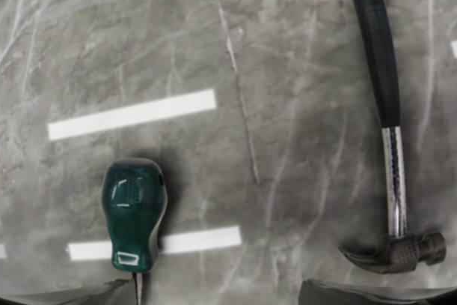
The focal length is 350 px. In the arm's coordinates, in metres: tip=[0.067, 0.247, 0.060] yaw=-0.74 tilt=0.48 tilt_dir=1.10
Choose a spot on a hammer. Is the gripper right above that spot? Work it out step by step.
Hammer: pixel (393, 256)
Going straight down, the gripper lands at: (235, 226)
Offset right in the image ≈ 0.086 m
Offset up in the image ≈ -0.016 m
Image right, in the arm's axes = (cos(yaw), sin(yaw)) = (cos(-0.74), sin(-0.74)) = (0.738, -0.674)
Image up, in the arm's axes = (-sin(yaw), cos(yaw)) = (0.674, 0.738)
Move = offset right × image right + offset up × image up = 0.086 × (0.738, -0.674) + (-0.016) × (0.674, 0.738) = (0.053, -0.070) m
Goal = tip + move = (0.067, 0.247) + (0.053, -0.070) = (0.120, 0.177) m
Length of the move = √(0.053² + (-0.070)²) = 0.088 m
Lined up (within 0.02 m)? 0.088 ≥ 0.02, so no
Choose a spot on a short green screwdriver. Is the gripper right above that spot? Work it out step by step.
Short green screwdriver: pixel (124, 186)
Going straight down, the gripper lands at: (235, 226)
Offset right in the image ≈ -0.051 m
Offset up in the image ≈ 0.025 m
Image right, in the arm's axes = (cos(yaw), sin(yaw)) = (cos(-0.74), sin(-0.74)) = (0.738, -0.674)
Image up, in the arm's axes = (-sin(yaw), cos(yaw)) = (0.674, 0.738)
Move = offset right × image right + offset up × image up = -0.051 × (0.738, -0.674) + 0.025 × (0.674, 0.738) = (-0.021, 0.053) m
Goal = tip + move = (0.067, 0.247) + (-0.021, 0.053) = (0.046, 0.300) m
Length of the move = √((-0.021)² + 0.053²) = 0.057 m
Lined up (within 0.02 m)? 0.057 ≥ 0.02, so no
